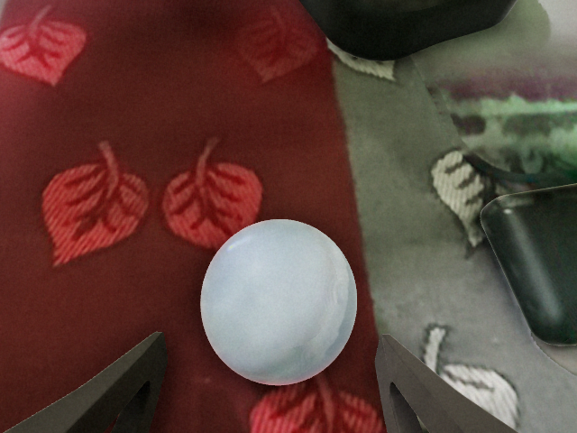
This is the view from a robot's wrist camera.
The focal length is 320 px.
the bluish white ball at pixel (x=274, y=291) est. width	0.054 m
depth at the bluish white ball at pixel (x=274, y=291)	0.097 m
